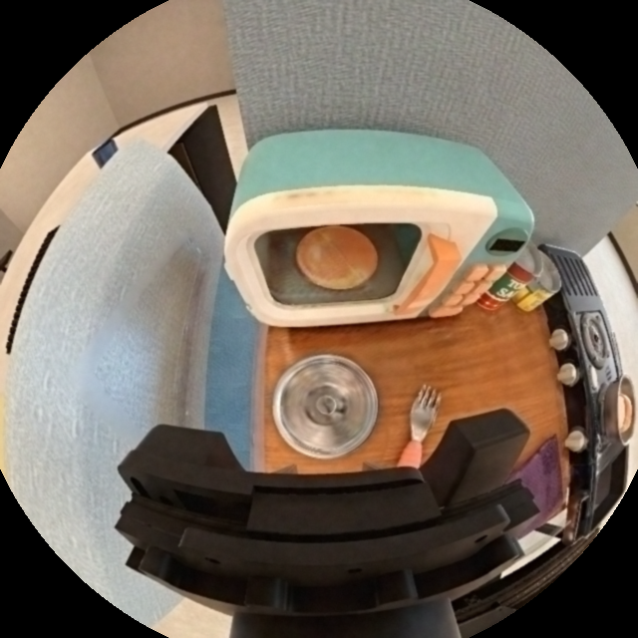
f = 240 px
### Does the silver pot lid @ (339, 407) lie beyond 5 inches of the camera? True or false?
true

### Given the teal toy microwave @ (430, 203) and the black toy stove @ (586, 313), return the one farther from the camera.
The black toy stove is further.

### Where along the depth axis is the fork @ (423, 413), counting from the camera in inches?
Maybe 7.9 inches.

